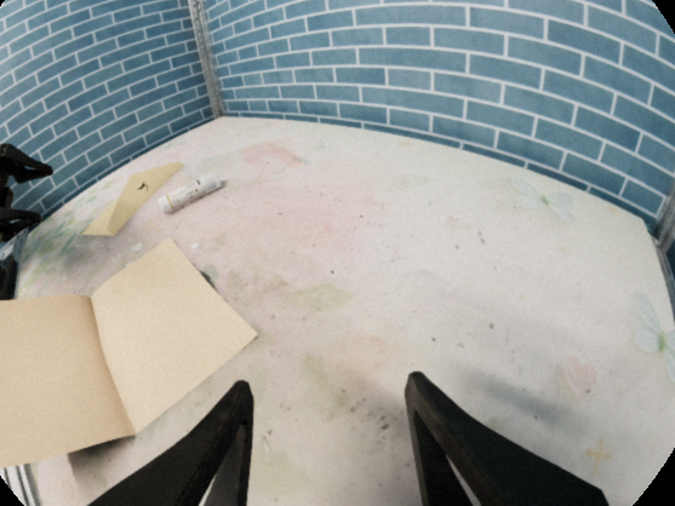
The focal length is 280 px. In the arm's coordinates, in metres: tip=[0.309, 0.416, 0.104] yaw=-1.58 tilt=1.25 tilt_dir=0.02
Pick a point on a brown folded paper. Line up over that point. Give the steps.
Brown folded paper: at (64, 391)
Going straight down, the gripper lands at: (341, 429)
Gap right in the image ≈ -0.217 m
Gap up in the image ≈ -0.006 m (measured parallel to the ground, though from here the point appears above the landing spot)
Image right, in the arm's axes = (cos(yaw), sin(yaw)) = (cos(-1.58), sin(-1.58)) = (-0.009, -1.000)
Image up, in the arm's axes = (-sin(yaw), cos(yaw)) = (1.000, -0.009)
Move = gap right · image right + gap up · image up = -0.217 · (-0.009, -1.000) + (-0.006) · (1.000, -0.009) = (-0.004, 0.217) m
Goal = tip + move = (0.309, 0.416) + (-0.004, 0.217) = (0.305, 0.633) m
Length of the move = √((-0.004)² + 0.217²) = 0.217 m
Lined up to begin with (within 0.02 m)? 0.217 ≥ 0.02, so no
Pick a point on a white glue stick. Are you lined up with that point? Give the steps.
White glue stick: at (182, 199)
Going straight down, the gripper lands at: (341, 429)
Gap right in the image ≈ -0.203 m
Gap up in the image ≈ 0.285 m
Image right, in the arm's axes = (cos(yaw), sin(yaw)) = (cos(-1.58), sin(-1.58)) = (-0.009, -1.000)
Image up, in the arm's axes = (-sin(yaw), cos(yaw)) = (1.000, -0.009)
Move = gap right · image right + gap up · image up = -0.203 · (-0.009, -1.000) + 0.285 · (1.000, -0.009) = (0.287, 0.200) m
Goal = tip + move = (0.309, 0.416) + (0.287, 0.200) = (0.596, 0.616) m
Length of the move = √(0.287² + 0.200²) = 0.350 m
Lined up (within 0.02 m)? 0.350 ≥ 0.02, so no
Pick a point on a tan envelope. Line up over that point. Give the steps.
Tan envelope: at (125, 203)
Going straight down, the gripper lands at: (341, 429)
Gap right in the image ≈ -0.325 m
Gap up in the image ≈ 0.299 m
Image right, in the arm's axes = (cos(yaw), sin(yaw)) = (cos(-1.58), sin(-1.58)) = (-0.009, -1.000)
Image up, in the arm's axes = (-sin(yaw), cos(yaw)) = (1.000, -0.009)
Move = gap right · image right + gap up · image up = -0.325 · (-0.009, -1.000) + 0.299 · (1.000, -0.009) = (0.302, 0.322) m
Goal = tip + move = (0.309, 0.416) + (0.302, 0.322) = (0.611, 0.738) m
Length of the move = √(0.302² + 0.322²) = 0.441 m
Lined up to begin with (within 0.02 m)? 0.441 ≥ 0.02, so no
